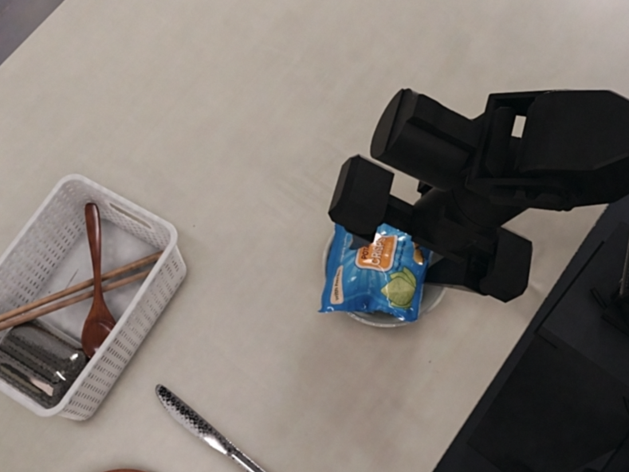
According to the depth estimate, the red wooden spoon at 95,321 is 80.1 centimetres from the camera.
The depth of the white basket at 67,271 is 87.3 centimetres.
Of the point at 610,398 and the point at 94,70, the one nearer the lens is the point at 610,398.
